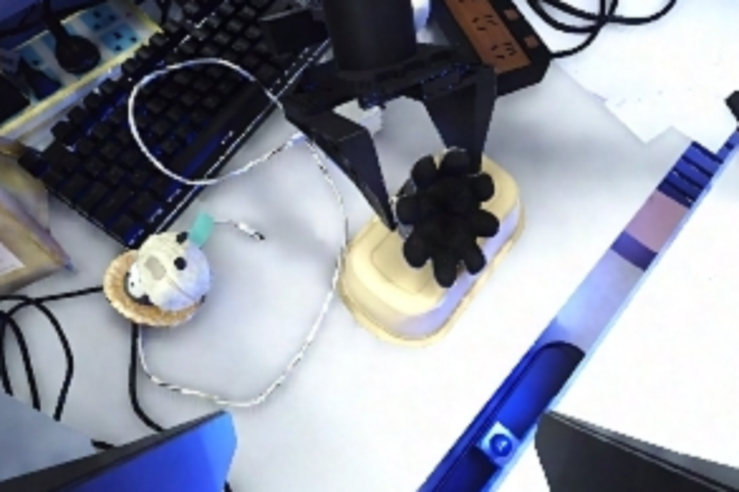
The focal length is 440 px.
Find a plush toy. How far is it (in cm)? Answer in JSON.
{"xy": [175, 268], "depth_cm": 32.7}
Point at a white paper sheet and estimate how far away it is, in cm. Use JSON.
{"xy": [631, 74], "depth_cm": 46.8}
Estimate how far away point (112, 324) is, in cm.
37.0
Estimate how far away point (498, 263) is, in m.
0.39
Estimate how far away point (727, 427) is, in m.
0.34
